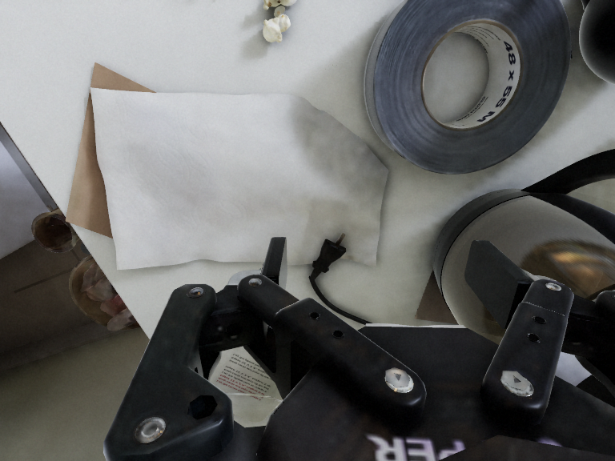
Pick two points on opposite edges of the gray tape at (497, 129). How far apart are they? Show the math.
Actual size ≈ 15.9 cm
Edge pixels: (363, 87), (564, 87)
Size in the image = 564 − 363 = 201 px
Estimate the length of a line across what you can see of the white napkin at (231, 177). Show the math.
Actual size ≈ 27.8 cm
Edge pixels: (103, 178), (387, 176)
Size in the image = √((387 − 103)² + (178 − 176)²) = 284 px
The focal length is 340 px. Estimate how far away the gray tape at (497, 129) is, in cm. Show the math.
Distance from the camera = focal length × actual size ÷ size in the image = 340 × 15.9 ÷ 201 = 26.9 cm
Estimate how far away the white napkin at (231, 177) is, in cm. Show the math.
Distance from the camera = focal length × actual size ÷ size in the image = 340 × 27.8 ÷ 284 = 33.3 cm
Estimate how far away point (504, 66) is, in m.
0.285
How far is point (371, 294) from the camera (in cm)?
40.2
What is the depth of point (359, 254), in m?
0.365
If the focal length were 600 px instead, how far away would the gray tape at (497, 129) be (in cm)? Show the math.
Distance from the camera = focal length × actual size ÷ size in the image = 600 × 15.9 ÷ 201 = 47.5 cm
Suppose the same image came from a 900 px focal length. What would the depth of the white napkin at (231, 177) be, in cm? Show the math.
Distance from the camera = focal length × actual size ÷ size in the image = 900 × 27.8 ÷ 284 = 88.1 cm
